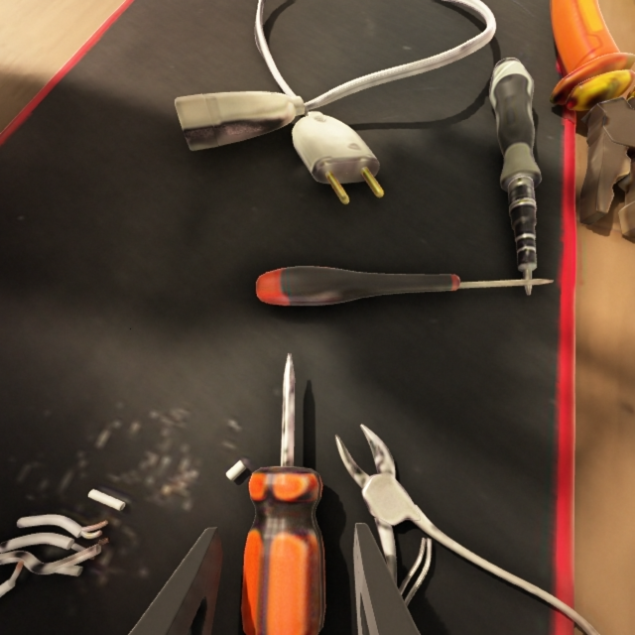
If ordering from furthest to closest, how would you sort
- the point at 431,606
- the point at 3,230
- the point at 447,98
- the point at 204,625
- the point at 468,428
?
the point at 447,98, the point at 3,230, the point at 468,428, the point at 431,606, the point at 204,625

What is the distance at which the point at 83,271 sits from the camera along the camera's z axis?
0.522 feet

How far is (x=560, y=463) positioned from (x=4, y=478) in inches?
7.85

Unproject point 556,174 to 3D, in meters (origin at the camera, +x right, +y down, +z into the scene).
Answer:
(0.125, -0.075, 0.184)

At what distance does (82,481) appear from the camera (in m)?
0.125

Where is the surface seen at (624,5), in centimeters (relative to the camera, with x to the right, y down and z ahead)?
(22.0, -22.3, 25.2)

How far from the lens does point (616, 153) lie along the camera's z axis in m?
0.176

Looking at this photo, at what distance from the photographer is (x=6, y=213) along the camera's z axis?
6.77 inches

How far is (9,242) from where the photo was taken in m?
0.165

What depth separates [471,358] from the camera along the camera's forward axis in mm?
144

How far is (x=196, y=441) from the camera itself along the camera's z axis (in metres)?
0.130

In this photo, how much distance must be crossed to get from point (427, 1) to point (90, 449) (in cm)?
33.7

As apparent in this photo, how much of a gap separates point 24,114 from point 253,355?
19.9 centimetres

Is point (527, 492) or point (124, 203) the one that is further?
point (124, 203)

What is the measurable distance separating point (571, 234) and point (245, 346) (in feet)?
0.529

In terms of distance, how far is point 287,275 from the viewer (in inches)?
5.56

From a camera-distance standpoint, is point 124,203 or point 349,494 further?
point 124,203
